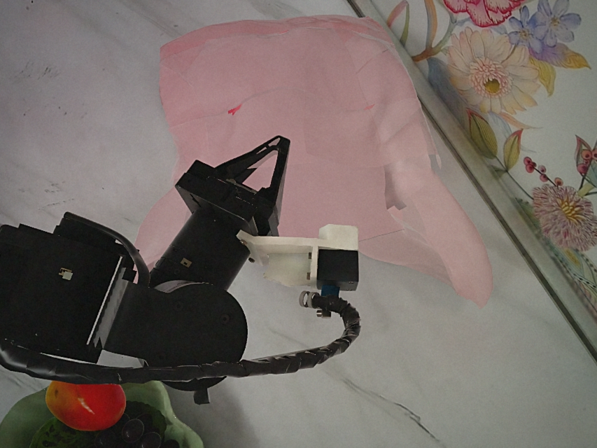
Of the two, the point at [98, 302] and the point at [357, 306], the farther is the point at [357, 306].
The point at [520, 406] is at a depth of 46 cm.
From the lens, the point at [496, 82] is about 49 cm away.
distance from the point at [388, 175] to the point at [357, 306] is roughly 16 cm
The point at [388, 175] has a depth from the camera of 46 cm.
